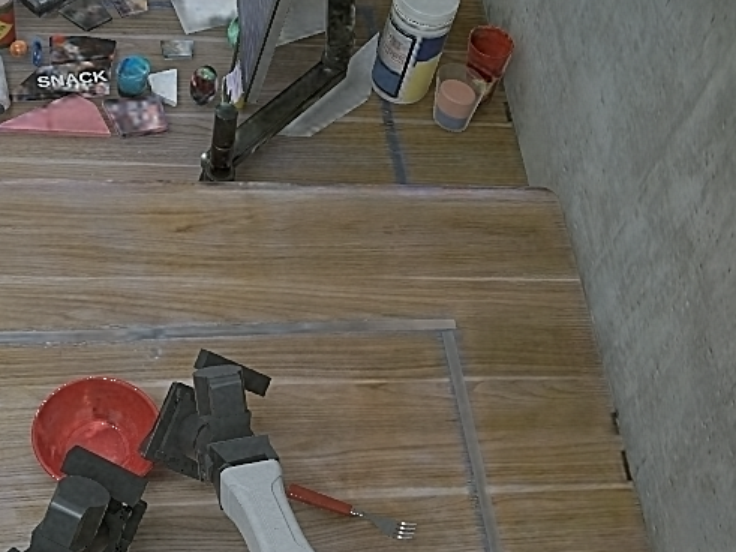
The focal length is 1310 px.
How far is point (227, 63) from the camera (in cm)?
225.3
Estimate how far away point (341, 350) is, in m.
1.839
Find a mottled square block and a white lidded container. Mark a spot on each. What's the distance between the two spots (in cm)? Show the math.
Mottled square block: pixel (126, 113), depth ≈ 213.2 cm
White lidded container: pixel (421, 47), depth ≈ 217.0 cm
Offset across the image ≈ 49.6 cm
Depth offset = 217.0 - 213.2 = 3.8 cm
Total distance = sqrt(offset across the image^2 + depth offset^2) = sqrt(49.6^2 + 3.8^2) = 49.7 cm
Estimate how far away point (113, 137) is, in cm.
211.8
